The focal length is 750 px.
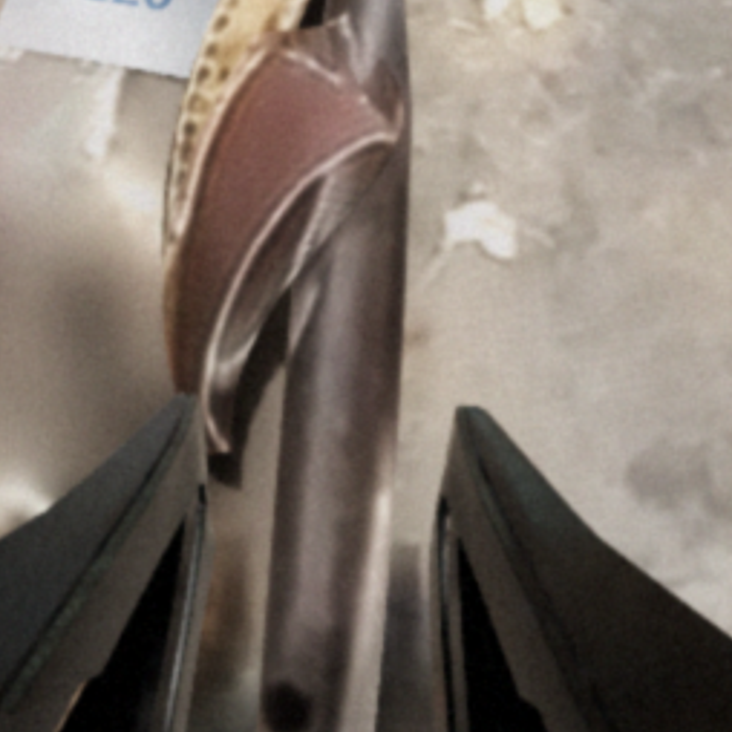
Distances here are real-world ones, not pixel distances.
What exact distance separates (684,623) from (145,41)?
0.18 m

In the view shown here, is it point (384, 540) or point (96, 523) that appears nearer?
point (96, 523)

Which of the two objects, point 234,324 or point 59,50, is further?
point 59,50

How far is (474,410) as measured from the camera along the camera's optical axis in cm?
9.7

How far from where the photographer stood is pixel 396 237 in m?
0.15

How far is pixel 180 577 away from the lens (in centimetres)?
9.1

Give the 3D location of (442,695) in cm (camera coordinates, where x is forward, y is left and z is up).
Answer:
(8.6, -1.0, -4.1)

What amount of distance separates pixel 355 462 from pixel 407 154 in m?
0.07

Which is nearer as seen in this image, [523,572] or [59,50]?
[523,572]

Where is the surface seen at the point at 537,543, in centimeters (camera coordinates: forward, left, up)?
(6.7, -1.6, -1.7)

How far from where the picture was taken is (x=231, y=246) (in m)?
0.15

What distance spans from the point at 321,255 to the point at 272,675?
8.9cm

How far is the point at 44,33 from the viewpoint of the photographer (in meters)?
0.18

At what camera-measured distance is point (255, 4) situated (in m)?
0.15

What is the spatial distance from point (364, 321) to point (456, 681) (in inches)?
3.08

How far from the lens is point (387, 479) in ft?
0.50

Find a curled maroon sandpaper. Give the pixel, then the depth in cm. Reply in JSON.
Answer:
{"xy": [263, 208], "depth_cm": 14.8}

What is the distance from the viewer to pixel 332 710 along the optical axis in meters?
0.14
